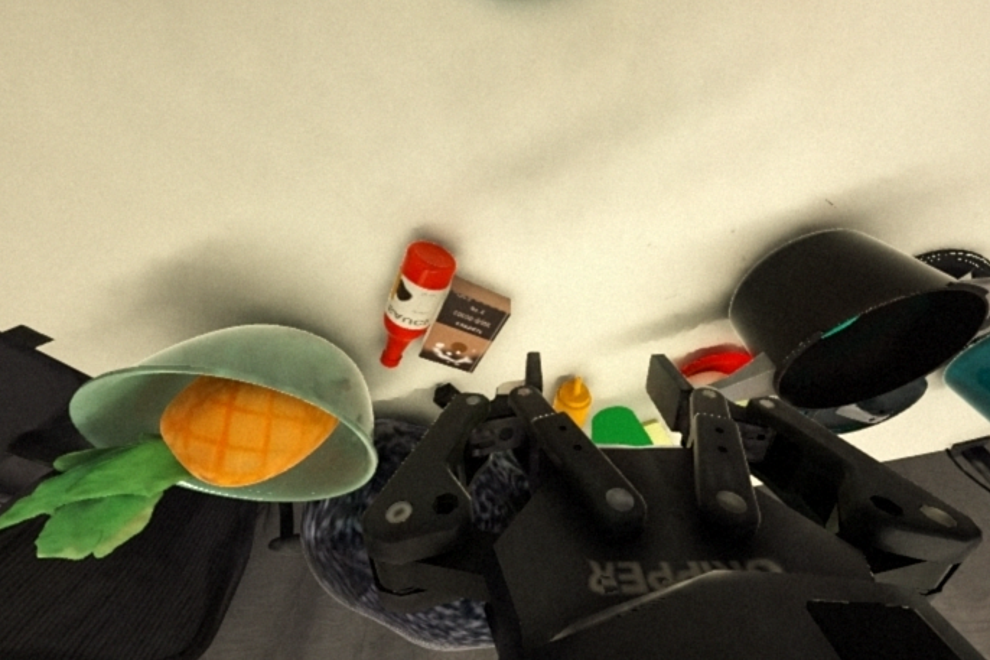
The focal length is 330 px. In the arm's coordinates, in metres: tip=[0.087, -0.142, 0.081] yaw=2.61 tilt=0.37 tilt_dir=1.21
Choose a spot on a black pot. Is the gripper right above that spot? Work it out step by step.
Black pot: pixel (852, 366)
Where the gripper would land: (567, 268)
Offset right in the picture ≈ 0.226 m
Offset up in the picture ≈ -0.057 m
Picture right, in the arm's axes = (cos(yaw), sin(yaw)) = (cos(2.61), sin(2.61)) = (-0.862, 0.507)
Picture up, in the arm's axes = (-sin(yaw), cos(yaw)) = (-0.507, -0.862)
Move = offset right × picture right + offset up × picture up = 0.226 × (-0.862, 0.507) + (-0.057) × (-0.507, -0.862) = (-0.166, 0.164) m
New position = tip + move = (0.087, -0.142) + (-0.166, 0.164) = (-0.079, 0.022) m
Length of the move = √((-0.166)² + 0.164²) = 0.233 m
Lined up (within 0.02 m)? 0.233 ≥ 0.02, so no
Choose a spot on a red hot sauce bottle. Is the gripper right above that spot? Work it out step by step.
Red hot sauce bottle: pixel (407, 314)
Where the gripper would land: (567, 268)
Offset right in the picture ≈ -0.112 m
Offset up in the picture ≈ -0.014 m
Picture right, in the arm's axes = (cos(yaw), sin(yaw)) = (cos(2.61), sin(2.61)) = (-0.862, 0.507)
Picture up, in the arm's axes = (-sin(yaw), cos(yaw)) = (-0.507, -0.862)
Move = offset right × picture right + offset up × picture up = -0.112 × (-0.862, 0.507) + (-0.014) × (-0.507, -0.862) = (0.104, -0.045) m
New position = tip + move = (0.087, -0.142) + (0.104, -0.045) = (0.191, -0.187) m
Length of the move = √(0.104² + (-0.045)²) = 0.113 m
Lined up (within 0.02 m)? 0.113 ≥ 0.02, so no
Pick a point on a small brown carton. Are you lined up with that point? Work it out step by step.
Small brown carton: pixel (458, 322)
Where the gripper would land: (567, 268)
Offset right in the picture ≈ -0.082 m
Offset up in the picture ≈ -0.033 m
Picture right, in the arm's axes = (cos(yaw), sin(yaw)) = (cos(2.61), sin(2.61)) = (-0.862, 0.507)
Picture up, in the arm's axes = (-sin(yaw), cos(yaw)) = (-0.507, -0.862)
Move = offset right × picture right + offset up × picture up = -0.082 × (-0.862, 0.507) + (-0.033) × (-0.507, -0.862) = (0.087, -0.013) m
New position = tip + move = (0.087, -0.142) + (0.087, -0.013) = (0.174, -0.155) m
Length of the move = √(0.087² + (-0.013)²) = 0.088 m
Lined up (within 0.02 m)? 0.088 ≥ 0.02, so no
